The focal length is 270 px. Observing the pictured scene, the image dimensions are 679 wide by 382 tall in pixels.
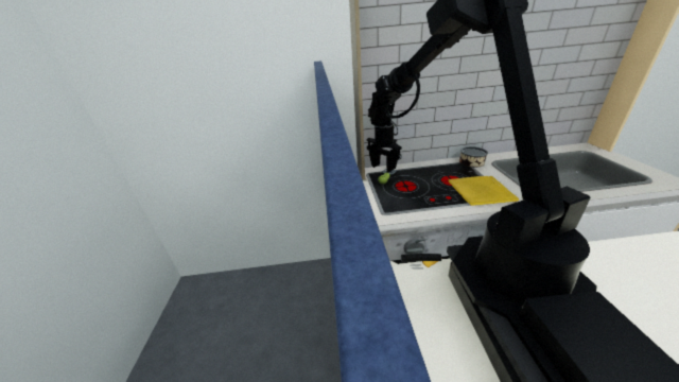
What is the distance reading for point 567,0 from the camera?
0.599m

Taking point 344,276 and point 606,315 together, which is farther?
point 606,315

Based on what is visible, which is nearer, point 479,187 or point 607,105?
point 479,187

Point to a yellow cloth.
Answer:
(486,191)

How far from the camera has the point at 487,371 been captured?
0.307 meters

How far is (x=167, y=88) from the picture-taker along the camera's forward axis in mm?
983

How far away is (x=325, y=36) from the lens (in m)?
0.944

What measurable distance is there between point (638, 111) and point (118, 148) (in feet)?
7.359

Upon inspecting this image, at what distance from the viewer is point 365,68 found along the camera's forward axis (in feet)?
2.078

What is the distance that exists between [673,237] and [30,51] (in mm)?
1638

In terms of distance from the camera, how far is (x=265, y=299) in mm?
1293

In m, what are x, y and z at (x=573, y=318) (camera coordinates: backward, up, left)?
(-0.267, -0.128, -0.233)

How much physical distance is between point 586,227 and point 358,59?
0.602 meters

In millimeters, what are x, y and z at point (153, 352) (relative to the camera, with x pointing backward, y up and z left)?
(-1115, -673, 775)

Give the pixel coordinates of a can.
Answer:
(476,157)

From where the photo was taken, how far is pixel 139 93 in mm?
984

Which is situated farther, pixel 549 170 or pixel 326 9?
pixel 326 9

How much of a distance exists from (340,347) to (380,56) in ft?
2.127

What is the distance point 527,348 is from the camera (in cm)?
27.7
